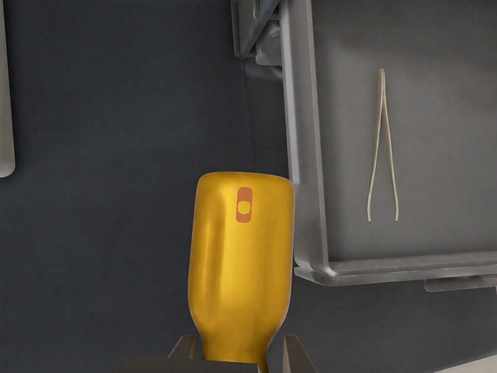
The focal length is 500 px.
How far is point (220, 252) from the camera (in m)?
0.12
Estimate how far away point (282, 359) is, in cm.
26.2
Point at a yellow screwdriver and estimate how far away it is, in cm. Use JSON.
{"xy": [232, 236], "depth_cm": 12.4}
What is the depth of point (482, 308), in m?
0.28
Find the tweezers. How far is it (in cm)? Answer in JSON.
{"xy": [379, 97], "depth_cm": 21.5}
